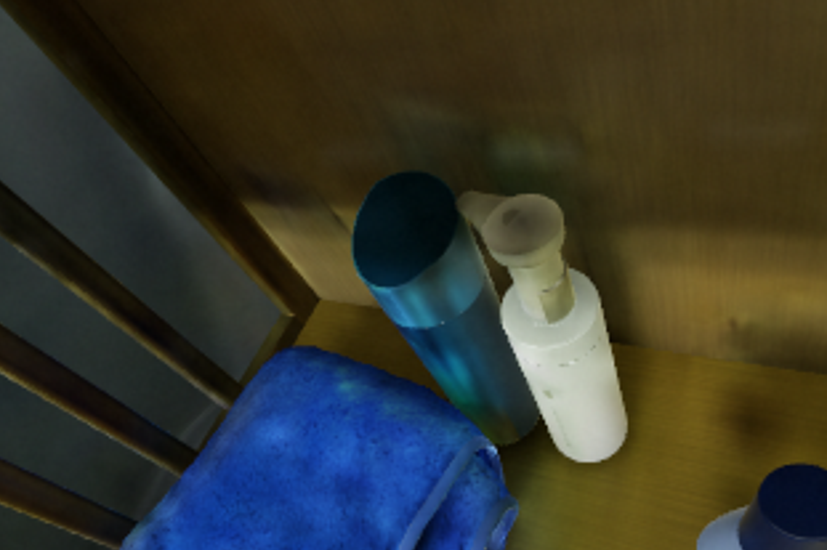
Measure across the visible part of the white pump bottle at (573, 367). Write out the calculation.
Physical span ~ 4.2 cm
Edges: (527, 379), (611, 358)
Span in the image = sqrt((611 - 527)**2 + (379 - 358)**2) = 87 px
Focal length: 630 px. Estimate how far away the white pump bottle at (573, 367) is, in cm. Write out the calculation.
Depth = focal length * physical span / span in the image = 630 * 4.2 / 87 = 30.4 cm
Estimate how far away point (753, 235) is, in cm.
28.7
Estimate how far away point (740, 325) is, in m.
0.35
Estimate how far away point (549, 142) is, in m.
0.28
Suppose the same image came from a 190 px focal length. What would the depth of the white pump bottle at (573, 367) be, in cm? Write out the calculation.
Depth = focal length * physical span / span in the image = 190 * 4.2 / 87 = 9.2 cm
